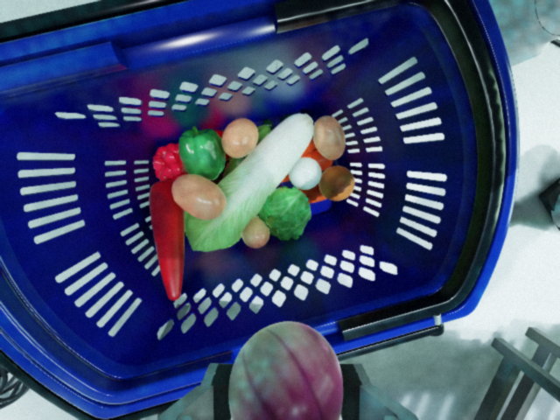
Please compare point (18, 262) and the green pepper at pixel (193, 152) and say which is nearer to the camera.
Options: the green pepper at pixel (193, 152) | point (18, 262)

point (18, 262)

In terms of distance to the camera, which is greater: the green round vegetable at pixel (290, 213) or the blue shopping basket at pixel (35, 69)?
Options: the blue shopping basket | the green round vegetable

the green round vegetable

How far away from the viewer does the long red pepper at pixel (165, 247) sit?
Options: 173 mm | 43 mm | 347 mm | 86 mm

347 mm

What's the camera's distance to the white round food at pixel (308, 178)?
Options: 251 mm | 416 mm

416 mm

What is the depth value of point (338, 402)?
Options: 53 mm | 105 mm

105 mm

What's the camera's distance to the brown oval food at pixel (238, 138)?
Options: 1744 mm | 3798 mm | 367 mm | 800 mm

367 mm

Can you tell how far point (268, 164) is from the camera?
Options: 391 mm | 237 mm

391 mm

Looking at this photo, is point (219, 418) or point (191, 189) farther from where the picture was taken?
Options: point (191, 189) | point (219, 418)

point (191, 189)

